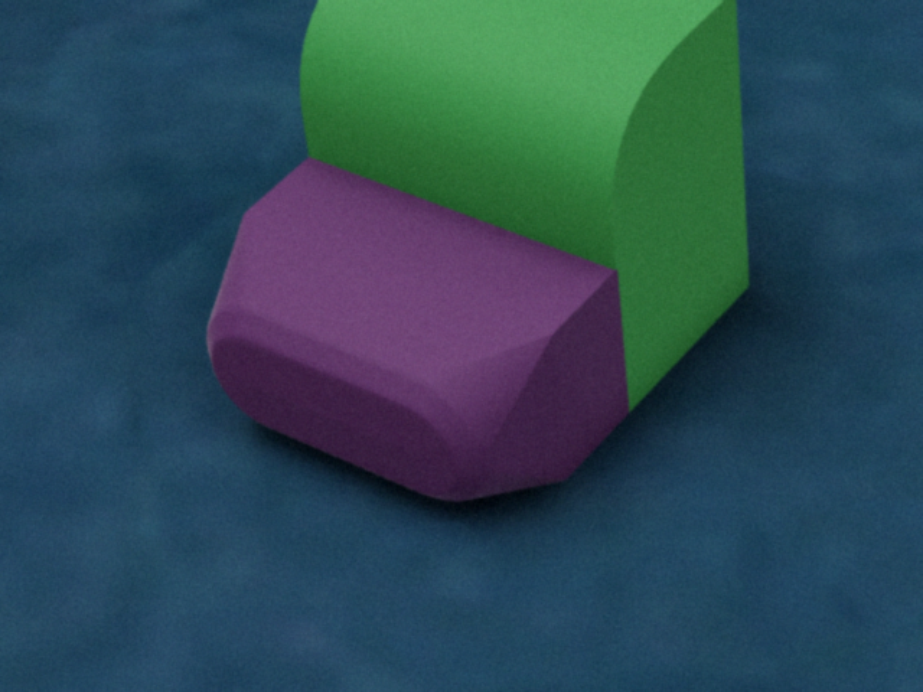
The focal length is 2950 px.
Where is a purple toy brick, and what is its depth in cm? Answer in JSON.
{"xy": [391, 327], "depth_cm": 47.5}
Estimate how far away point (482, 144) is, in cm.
48.1
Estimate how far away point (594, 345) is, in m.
0.48
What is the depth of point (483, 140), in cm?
48.0
